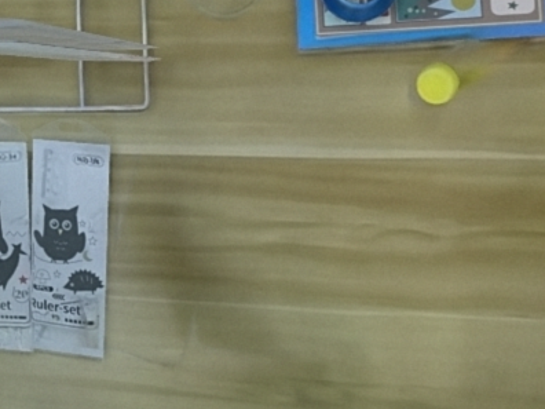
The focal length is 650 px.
I want to know how far the spot at (289,160) is from the camera.
[1] 34.0 centimeters
[2] 59.0 centimeters
-> 2
I want to know how far the white owl ruler packet at pixel (75,212) is from the camera.
[1] 34.6 centimeters
[2] 63.0 centimeters
[3] 19.0 centimeters
[4] 10.4 centimeters
-> 2
I want to know how far the spot at (380,232) is from the camera.
[1] 58.7 centimeters
[2] 93.5 centimeters
-> 1
I want to know how far the spot at (423,203) is from the camera.
[1] 29.0 centimeters
[2] 57.6 centimeters
-> 2
I want to know how far the spot at (141,135) is from the camera.
[1] 61.0 centimeters
[2] 23.8 centimeters
[3] 38.1 centimeters
-> 1
